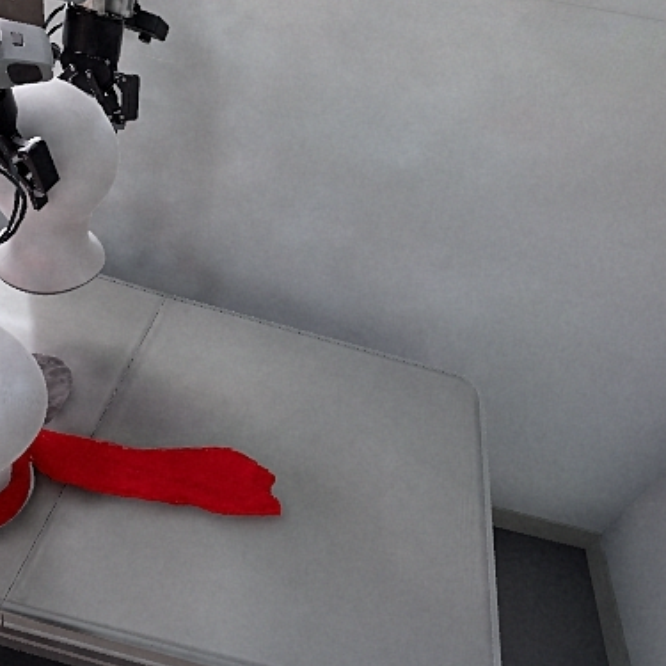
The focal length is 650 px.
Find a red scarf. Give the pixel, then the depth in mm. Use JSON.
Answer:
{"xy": [148, 476], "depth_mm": 853}

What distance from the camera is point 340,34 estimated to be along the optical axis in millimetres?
1069

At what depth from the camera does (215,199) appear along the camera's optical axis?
50.34 inches

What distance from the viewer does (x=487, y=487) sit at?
100.8 centimetres

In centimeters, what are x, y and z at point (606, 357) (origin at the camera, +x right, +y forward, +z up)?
(58.9, 144.9, -5.6)

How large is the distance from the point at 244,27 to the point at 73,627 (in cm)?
92.2

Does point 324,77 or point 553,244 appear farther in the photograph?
point 553,244

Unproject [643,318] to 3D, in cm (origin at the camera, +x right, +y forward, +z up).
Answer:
(63.3, 137.6, 2.7)

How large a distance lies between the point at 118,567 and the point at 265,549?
0.19 meters

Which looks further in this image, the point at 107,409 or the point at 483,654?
the point at 107,409

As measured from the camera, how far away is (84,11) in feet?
2.61

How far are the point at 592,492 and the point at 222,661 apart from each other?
1.30 meters

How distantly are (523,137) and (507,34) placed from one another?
0.17 meters

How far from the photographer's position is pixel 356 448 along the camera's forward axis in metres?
1.00

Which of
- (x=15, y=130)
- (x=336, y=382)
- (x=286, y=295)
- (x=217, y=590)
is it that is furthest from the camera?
(x=286, y=295)

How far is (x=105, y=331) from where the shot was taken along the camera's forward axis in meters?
1.05

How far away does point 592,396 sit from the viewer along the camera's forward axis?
60.07 inches

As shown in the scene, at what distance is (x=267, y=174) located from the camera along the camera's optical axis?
1.24 m
